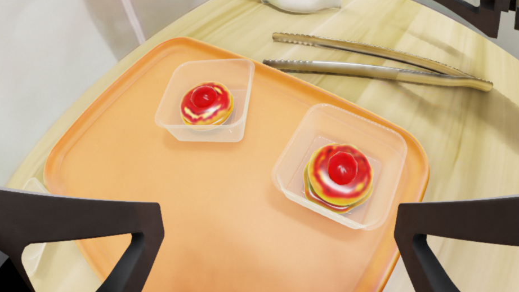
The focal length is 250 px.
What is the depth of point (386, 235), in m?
0.140
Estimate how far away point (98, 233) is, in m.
0.049
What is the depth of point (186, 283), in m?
0.130
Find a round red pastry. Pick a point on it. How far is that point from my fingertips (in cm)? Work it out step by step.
Where the fingertips would meet: at (278, 225), depth: about 8.5 cm
Round red pastry: at (348, 167), depth: about 14.2 cm
Forward = object depth - fingertip depth = 14.2 - 8.5 = 5.7 cm
Right of the fingertips: about 4.0 cm
Down from the fingertips: about -1.5 cm
Straight-line distance = sqrt(forward^2 + right^2 + down^2) = sqrt(5.7^2 + 4.0^2 + (-1.5)^2) = 7.1 cm
